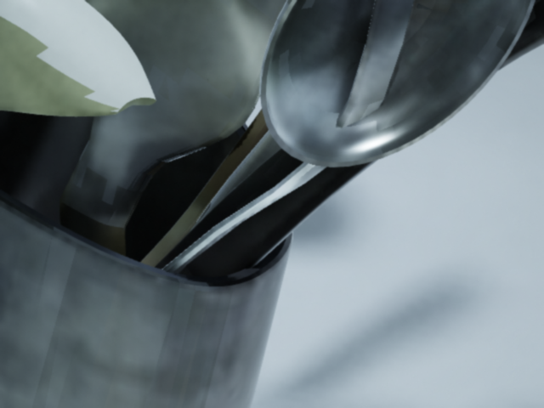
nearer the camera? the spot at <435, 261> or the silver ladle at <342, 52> The silver ladle at <342, 52>
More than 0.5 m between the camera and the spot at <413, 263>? Yes
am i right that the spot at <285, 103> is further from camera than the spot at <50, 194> No
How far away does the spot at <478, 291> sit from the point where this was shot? 0.76 m
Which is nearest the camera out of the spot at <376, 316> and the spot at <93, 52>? The spot at <93, 52>
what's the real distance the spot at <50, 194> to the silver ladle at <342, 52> 0.22 m
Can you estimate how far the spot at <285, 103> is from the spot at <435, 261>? 0.32 m
